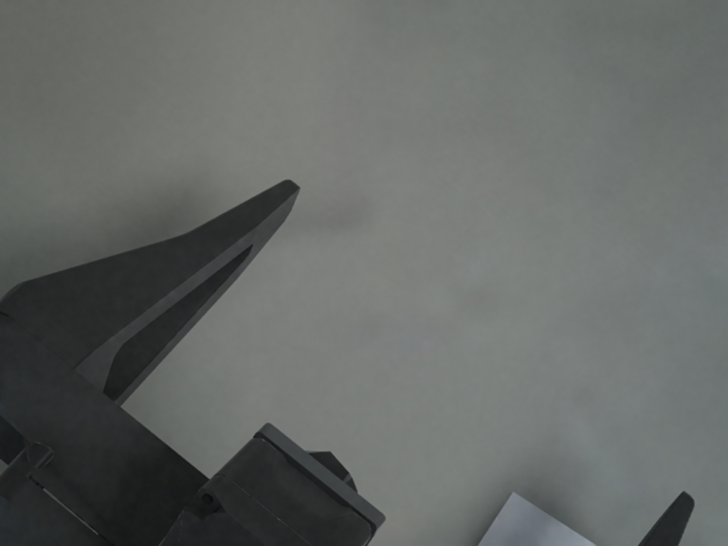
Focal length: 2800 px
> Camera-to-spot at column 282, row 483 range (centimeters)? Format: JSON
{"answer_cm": 44.4}
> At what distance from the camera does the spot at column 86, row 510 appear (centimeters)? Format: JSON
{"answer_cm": 50.8}
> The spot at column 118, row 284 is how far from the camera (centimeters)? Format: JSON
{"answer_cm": 53.4}
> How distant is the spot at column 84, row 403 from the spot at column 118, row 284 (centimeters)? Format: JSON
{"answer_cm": 2.8}
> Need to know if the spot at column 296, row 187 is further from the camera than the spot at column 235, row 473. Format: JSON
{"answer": true}
